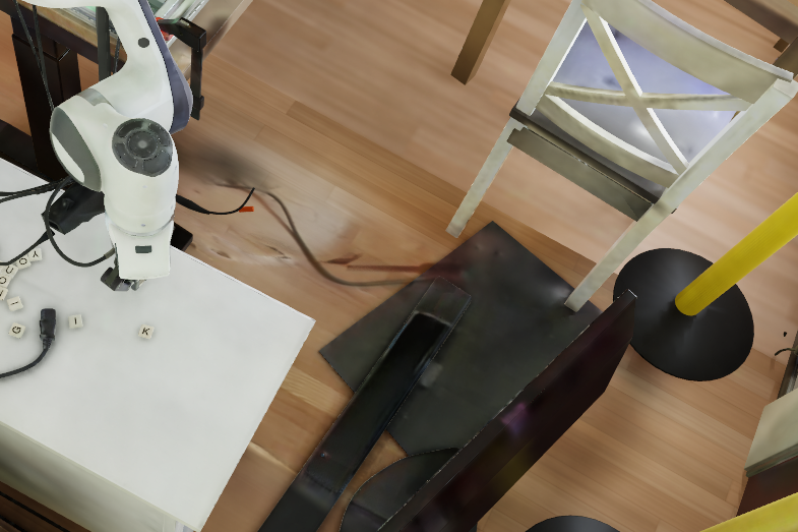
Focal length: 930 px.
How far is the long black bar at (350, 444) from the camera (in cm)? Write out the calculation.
True size ≈ 9.5 cm
Edge pixels: (329, 429), (366, 455)
Apparent size = sqrt((366 - 329)^2 + (455 - 429)^2) = 45 px
Distance from the camera = focal length * true size / apparent size = 930 * 9.5 / 45 = 196.3 cm
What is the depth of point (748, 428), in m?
2.108
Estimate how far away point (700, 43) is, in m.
1.407
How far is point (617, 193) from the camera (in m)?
1.857
